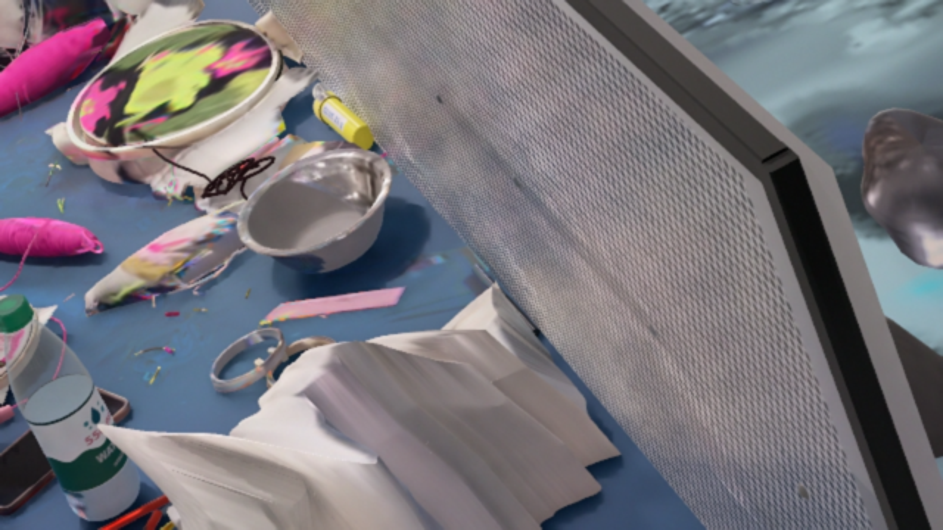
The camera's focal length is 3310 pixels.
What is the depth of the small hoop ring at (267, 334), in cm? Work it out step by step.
Real size ≈ 7.8 cm
Opposite edges: (212, 383), (282, 337)
Apparent size = √((282 - 212)² + (383 - 337)²) = 84 px
Depth = focal length × real size / apparent size = 3310 × 7.8 / 84 = 307.4 cm
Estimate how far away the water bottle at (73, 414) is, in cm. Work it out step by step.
Real size ≈ 6.6 cm
Opposite edges: (35, 435), (102, 400)
Apparent size = √((102 - 35)² + (435 - 400)²) = 76 px
Depth = focal length × real size / apparent size = 3310 × 6.6 / 76 = 287.4 cm
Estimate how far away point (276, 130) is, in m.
3.347
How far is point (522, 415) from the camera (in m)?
2.701
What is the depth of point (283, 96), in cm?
339.7
